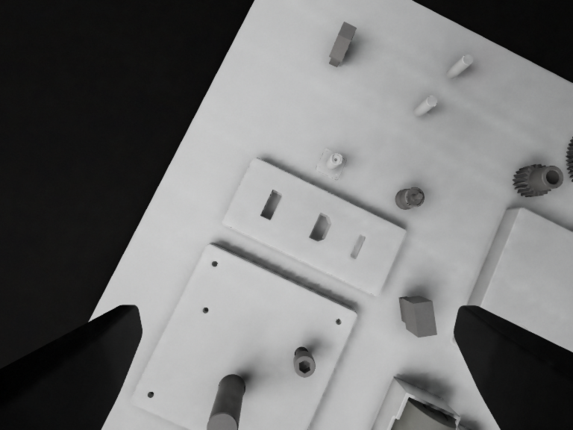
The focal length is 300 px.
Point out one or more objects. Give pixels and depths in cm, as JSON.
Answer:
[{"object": "small round grey fitting", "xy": [404, 201], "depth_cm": 20.2}, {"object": "small grey block", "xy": [338, 57], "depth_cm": 20.5}, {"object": "small grey fastener", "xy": [308, 368], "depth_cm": 18.1}, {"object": "grey rectangular block", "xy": [420, 310], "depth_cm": 18.5}, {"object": "grey cylinder peg", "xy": [230, 410], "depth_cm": 15.5}, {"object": "small grey gear", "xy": [531, 185], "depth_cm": 21.1}]

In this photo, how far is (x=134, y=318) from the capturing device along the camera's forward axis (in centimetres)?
7.9

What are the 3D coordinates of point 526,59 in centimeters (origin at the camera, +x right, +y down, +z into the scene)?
(18.2, -11.8, 22.8)

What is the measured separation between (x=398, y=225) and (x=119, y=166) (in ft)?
0.661

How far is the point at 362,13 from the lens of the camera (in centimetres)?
22.1

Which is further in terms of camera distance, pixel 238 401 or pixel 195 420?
pixel 195 420

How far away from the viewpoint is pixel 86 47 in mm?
213

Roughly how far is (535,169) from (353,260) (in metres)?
0.144

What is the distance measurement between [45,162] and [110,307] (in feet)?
0.361

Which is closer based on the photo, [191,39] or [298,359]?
[298,359]

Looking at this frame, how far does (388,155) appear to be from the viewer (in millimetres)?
217

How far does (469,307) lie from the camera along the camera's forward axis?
0.078m

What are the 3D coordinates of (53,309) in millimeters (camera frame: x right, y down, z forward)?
(-157, 64, 202)

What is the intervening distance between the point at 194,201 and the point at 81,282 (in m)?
0.094

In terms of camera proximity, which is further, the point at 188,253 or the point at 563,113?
the point at 563,113

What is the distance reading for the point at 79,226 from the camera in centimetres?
20.6

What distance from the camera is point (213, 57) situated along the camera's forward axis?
0.219 meters

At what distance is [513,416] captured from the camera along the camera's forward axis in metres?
0.063
